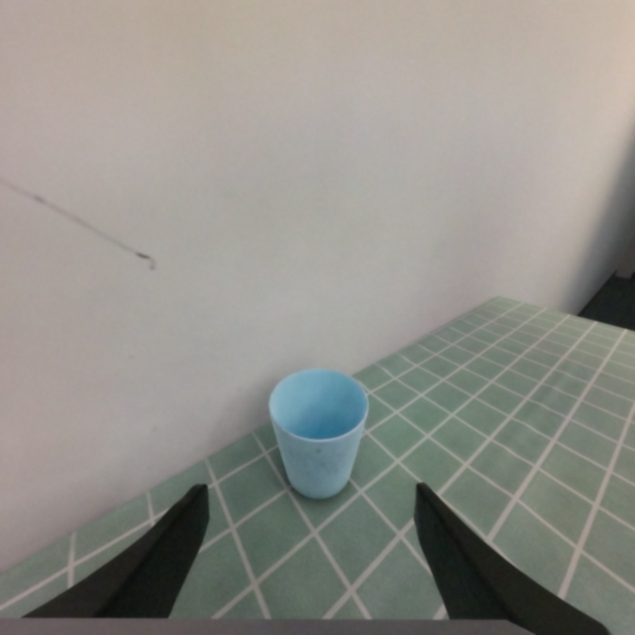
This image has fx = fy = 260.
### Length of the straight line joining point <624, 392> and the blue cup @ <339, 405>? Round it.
0.36 m

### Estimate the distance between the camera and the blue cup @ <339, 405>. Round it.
0.24 m

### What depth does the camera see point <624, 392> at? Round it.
0.32 m

